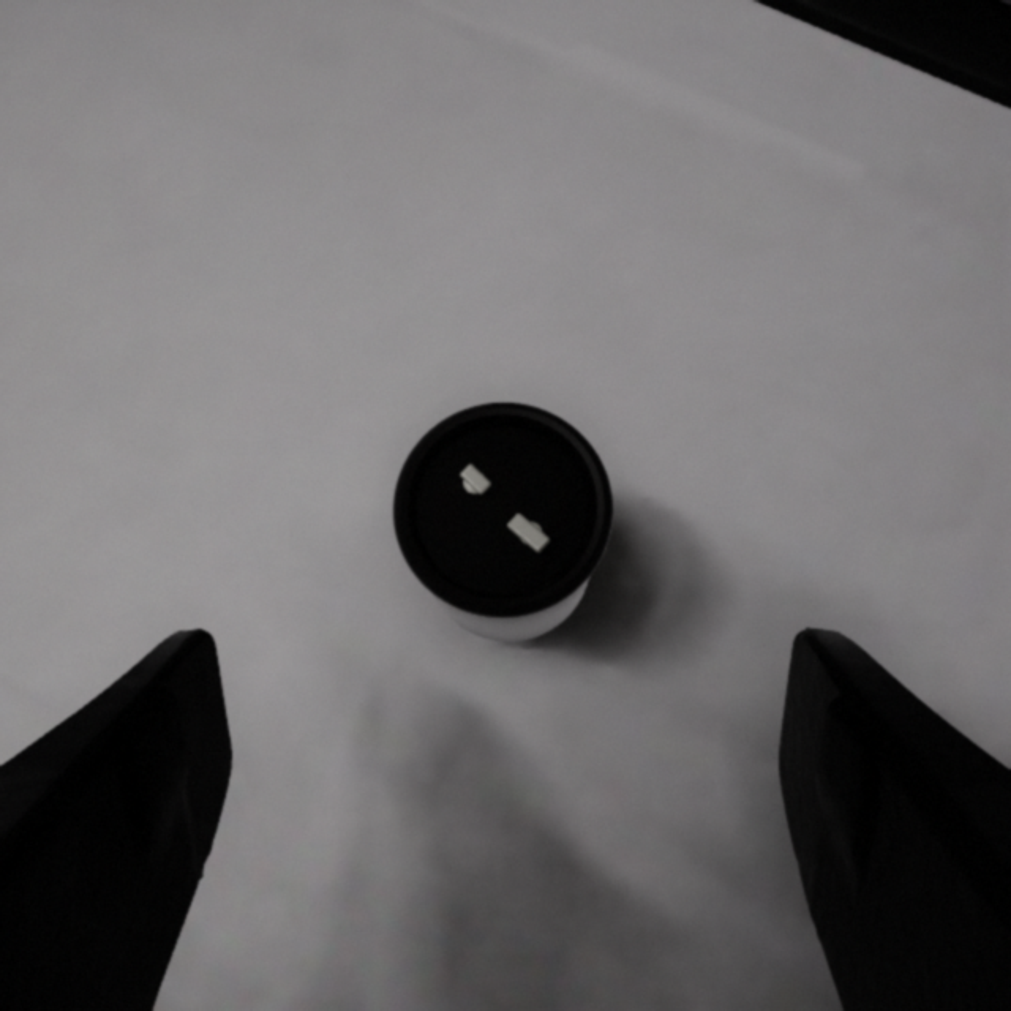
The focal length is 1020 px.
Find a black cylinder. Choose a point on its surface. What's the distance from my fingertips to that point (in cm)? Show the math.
Where the fingertips would meet: at (513, 683), depth: about 12.2 cm
Black cylinder: at (545, 526), depth: about 13.2 cm
Forward = object depth - fingertip depth = 13.2 - 12.2 = 1.0 cm
Right of the fingertips: about 0.4 cm
Down from the fingertips: about -1.9 cm
Total distance = sqrt(forward^2 + right^2 + down^2) = sqrt(1.0^2 + 0.4^2 + (-1.9)^2) = 2.2 cm
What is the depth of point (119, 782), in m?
0.092
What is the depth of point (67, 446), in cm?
18.0
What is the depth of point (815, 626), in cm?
17.1
